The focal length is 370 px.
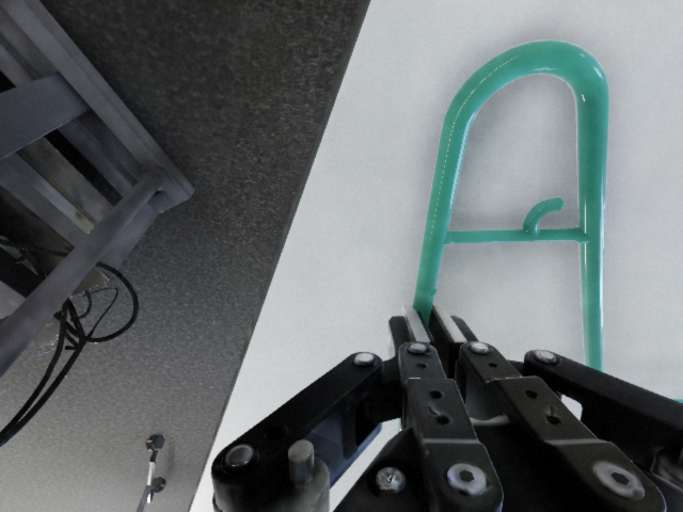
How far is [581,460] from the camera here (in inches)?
2.65

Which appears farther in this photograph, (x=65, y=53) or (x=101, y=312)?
(x=101, y=312)

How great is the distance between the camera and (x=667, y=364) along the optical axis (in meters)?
0.209

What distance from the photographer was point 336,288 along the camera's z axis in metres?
0.175

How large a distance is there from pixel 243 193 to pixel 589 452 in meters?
0.981

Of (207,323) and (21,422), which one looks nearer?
(21,422)

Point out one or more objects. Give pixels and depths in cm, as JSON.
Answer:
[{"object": "green hanger", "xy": [591, 200], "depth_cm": 12.0}]

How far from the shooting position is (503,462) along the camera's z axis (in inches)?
3.04

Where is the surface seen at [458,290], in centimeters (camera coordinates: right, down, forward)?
(5.6, 1.6, 17.5)

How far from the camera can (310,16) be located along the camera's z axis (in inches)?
28.63

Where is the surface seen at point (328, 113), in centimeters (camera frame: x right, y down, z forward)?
(-0.5, -4.8, 12.4)

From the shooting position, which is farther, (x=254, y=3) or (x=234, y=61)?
(x=234, y=61)

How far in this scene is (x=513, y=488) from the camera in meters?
0.071

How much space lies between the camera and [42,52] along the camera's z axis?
71.4 cm

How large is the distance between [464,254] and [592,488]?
0.353 ft

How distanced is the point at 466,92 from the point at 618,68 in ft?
0.183

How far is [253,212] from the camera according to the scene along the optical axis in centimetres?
101.6

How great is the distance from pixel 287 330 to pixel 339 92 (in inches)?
4.81
